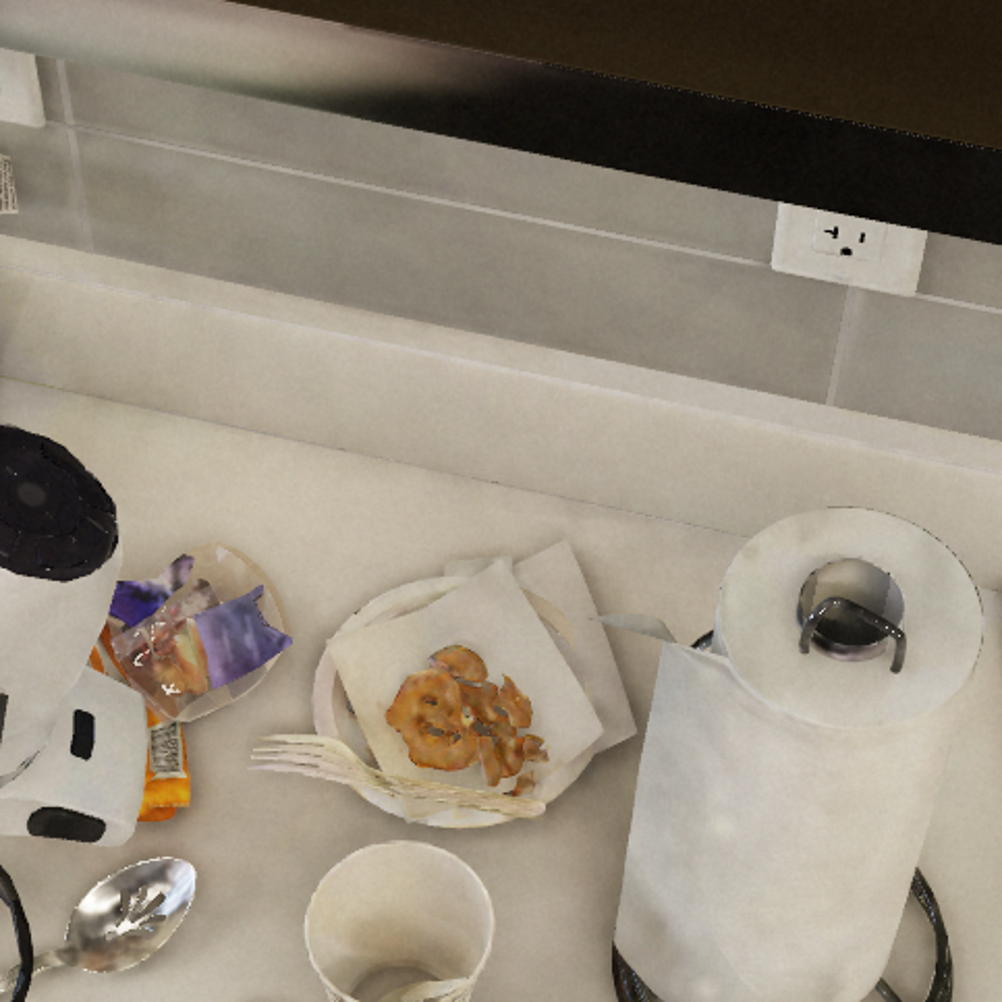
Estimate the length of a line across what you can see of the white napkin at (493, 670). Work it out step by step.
Actual span ≈ 13.8 cm
Opposite edges: (361, 724), (603, 627)
Span in the image = √((603 − 361)² + (724 − 627)²) = 261 px
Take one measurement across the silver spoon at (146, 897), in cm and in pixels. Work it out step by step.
Actual span ≈ 7.5 cm
Opposite edges: (78, 966), (184, 860)
Span in the image = √((184 − 78)² + (966 − 860)²) = 150 px
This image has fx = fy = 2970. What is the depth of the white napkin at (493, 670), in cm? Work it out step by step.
Depth = focal length × actual span ÷ span in the image = 2970 × 13.8 ÷ 261 = 157.0 cm
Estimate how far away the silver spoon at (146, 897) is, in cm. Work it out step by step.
Depth = focal length × actual span ÷ span in the image = 2970 × 7.5 ÷ 150 = 148.5 cm
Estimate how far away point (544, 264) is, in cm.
148.5
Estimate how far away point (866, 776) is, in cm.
120.6
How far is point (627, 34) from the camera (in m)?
0.902
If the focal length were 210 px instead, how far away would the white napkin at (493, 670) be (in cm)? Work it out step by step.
Depth = focal length × actual span ÷ span in the image = 210 × 13.8 ÷ 261 = 11.1 cm
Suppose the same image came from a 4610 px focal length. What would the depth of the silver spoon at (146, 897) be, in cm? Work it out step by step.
Depth = focal length × actual span ÷ span in the image = 4610 × 7.5 ÷ 150 = 230.5 cm
